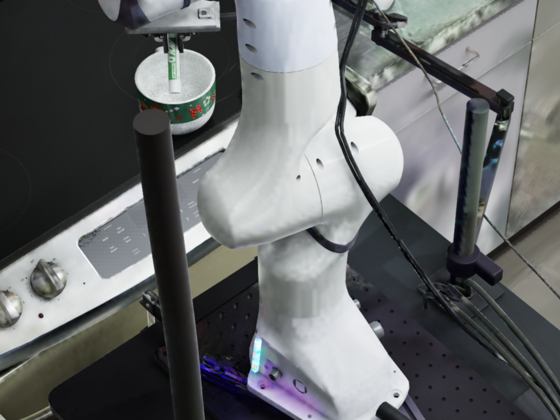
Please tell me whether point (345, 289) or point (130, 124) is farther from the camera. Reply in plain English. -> In this photo, of point (345, 289) and point (130, 124), the more distant one is point (130, 124).
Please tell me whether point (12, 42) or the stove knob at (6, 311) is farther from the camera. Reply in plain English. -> In this photo, of point (12, 42) and the stove knob at (6, 311), the more distant one is point (12, 42).
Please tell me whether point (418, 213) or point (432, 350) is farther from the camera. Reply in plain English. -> In this photo, of point (418, 213) and point (432, 350), the more distant one is point (418, 213).
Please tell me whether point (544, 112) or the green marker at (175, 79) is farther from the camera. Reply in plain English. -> In this photo, of point (544, 112) and the green marker at (175, 79), the more distant one is point (544, 112).
